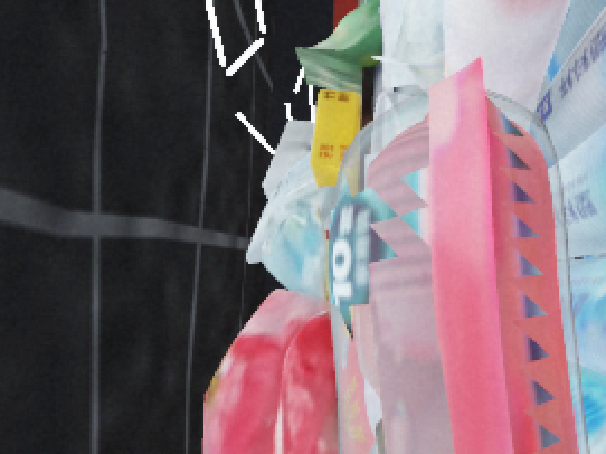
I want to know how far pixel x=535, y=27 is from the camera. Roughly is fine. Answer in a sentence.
From the look of it, pixel x=535, y=27 is 20 centimeters from the camera.
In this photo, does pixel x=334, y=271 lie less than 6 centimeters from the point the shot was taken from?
no
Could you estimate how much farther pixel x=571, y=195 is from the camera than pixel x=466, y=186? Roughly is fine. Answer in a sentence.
Along the optical axis, pixel x=571, y=195 lies beyond pixel x=466, y=186 by 12 centimeters.
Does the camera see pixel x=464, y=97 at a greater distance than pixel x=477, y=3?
no
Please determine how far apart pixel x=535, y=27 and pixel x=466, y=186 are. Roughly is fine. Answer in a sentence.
A straight line from pixel x=535, y=27 to pixel x=466, y=186 would be 18 centimeters long.
